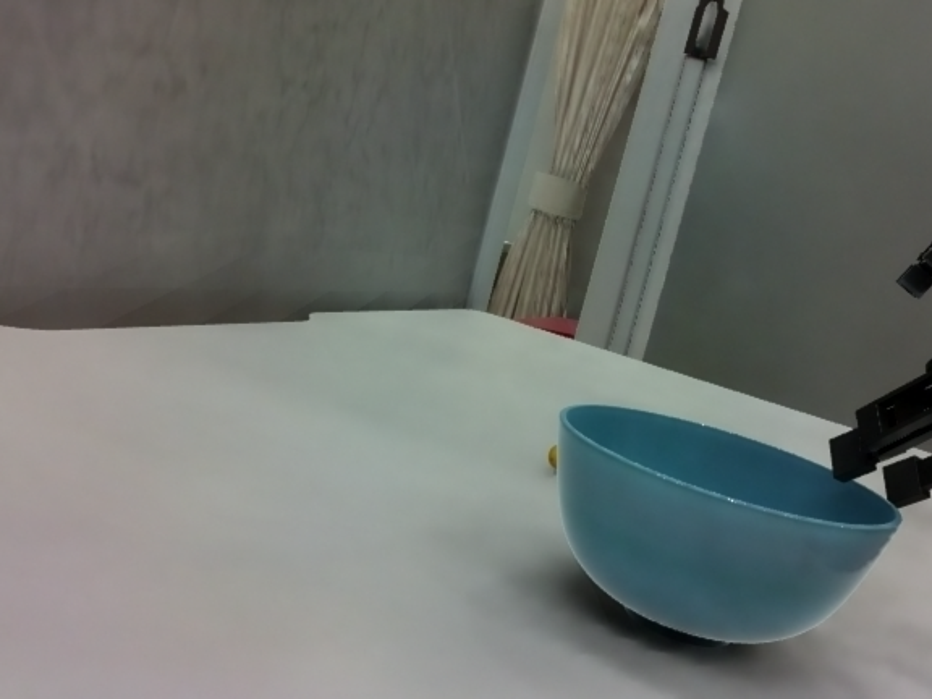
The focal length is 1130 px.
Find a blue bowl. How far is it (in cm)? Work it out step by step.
Position in the image: (738, 520)
Edges: (558, 488), (855, 587)
Apparent size = sqrt((855 - 558)^2 + (587 - 488)^2) = 313 px
Real size: about 12.2 cm
Depth = focal length * real size / apparent size = 1130 * 12.2 / 313 = 44.0 cm
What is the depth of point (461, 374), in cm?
94.5
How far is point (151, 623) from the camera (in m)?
0.362
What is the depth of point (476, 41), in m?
1.220
